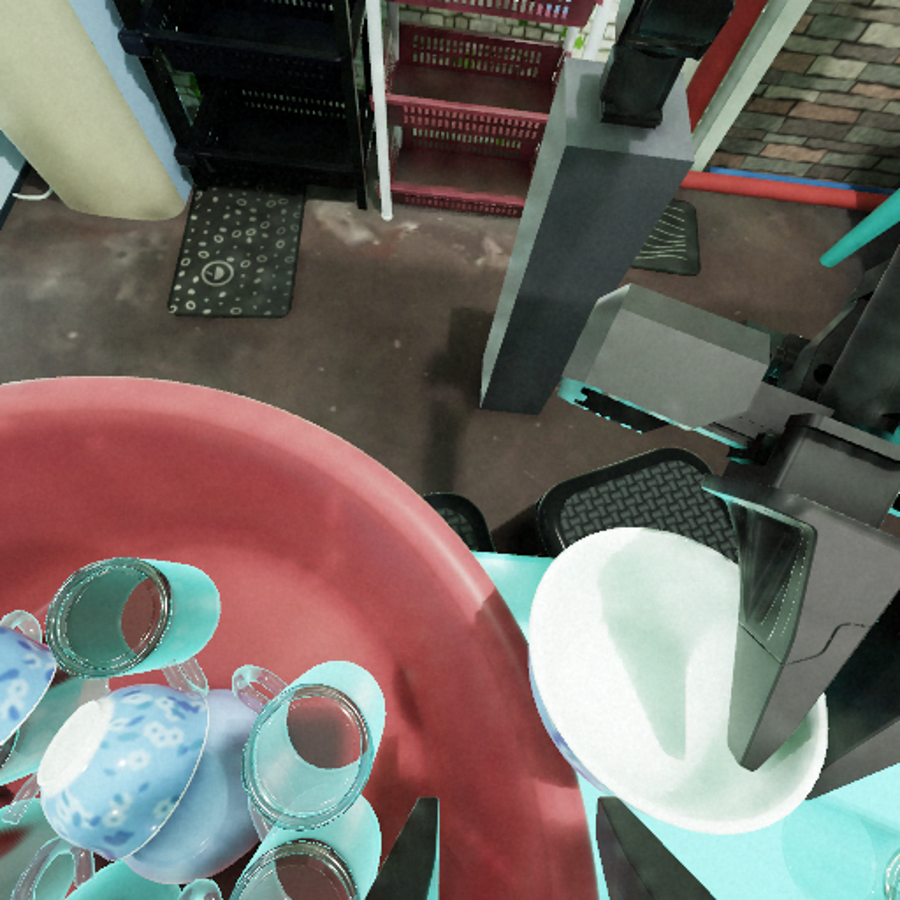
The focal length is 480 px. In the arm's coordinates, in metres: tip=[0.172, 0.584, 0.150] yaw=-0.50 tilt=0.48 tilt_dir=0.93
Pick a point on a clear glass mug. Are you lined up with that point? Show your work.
Clear glass mug: pixel (336, 732)
Where the gripper would land: (454, 700)
Gap right in the image ≈ -0.058 m
Gap up in the image ≈ -0.012 m
Image right, in the arm's axes = (cos(yaw), sin(yaw)) = (cos(-0.50), sin(-0.50)) = (0.878, -0.479)
Image up, in the arm's axes = (-sin(yaw), cos(yaw)) = (0.479, 0.878)
Move = gap right × image right + gap up × image up = -0.058 × (0.878, -0.479) + (-0.012) × (0.479, 0.878) = (-0.057, 0.017) m
New position = tip + move = (0.172, 0.584) + (-0.057, 0.017) = (0.115, 0.601) m
Distance to move = √((-0.057)² + 0.017²) = 0.059 m
Lined up (within 0.02 m)? 0.059 ≥ 0.02, so no
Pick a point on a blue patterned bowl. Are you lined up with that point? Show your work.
Blue patterned bowl: pixel (137, 733)
Where the gripper would land: (454, 700)
Gap right in the image ≈ -0.159 m
Gap up in the image ≈ -0.015 m
Image right, in the arm's axes = (cos(yaw), sin(yaw)) = (cos(-0.50), sin(-0.50)) = (0.878, -0.479)
Image up, in the arm's axes = (-sin(yaw), cos(yaw)) = (0.479, 0.878)
Move = gap right × image right + gap up × image up = -0.159 × (0.878, -0.479) + (-0.015) × (0.479, 0.878) = (-0.147, 0.063) m
New position = tip + move = (0.172, 0.584) + (-0.147, 0.063) = (0.025, 0.647) m
Distance to move = √((-0.147)² + 0.063²) = 0.160 m
Lined up (within 0.02 m)? 0.160 ≥ 0.02, so no
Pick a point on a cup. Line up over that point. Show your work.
Cup: pixel (125, 633)
Where the gripper would land: (454, 700)
Gap right in the image ≈ -0.172 m
Gap up in the image ≈ 0.031 m
Image right, in the arm's axes = (cos(yaw), sin(yaw)) = (cos(-0.50), sin(-0.50)) = (0.878, -0.479)
Image up, in the arm's axes = (-sin(yaw), cos(yaw)) = (0.479, 0.878)
Move = gap right × image right + gap up × image up = -0.172 × (0.878, -0.479) + 0.031 × (0.479, 0.878) = (-0.136, 0.110) m
New position = tip + move = (0.172, 0.584) + (-0.136, 0.110) = (0.036, 0.694) m
Distance to move = √((-0.136)² + 0.110²) = 0.175 m
Lined up to begin with (within 0.02 m)? 0.175 ≥ 0.02, so no
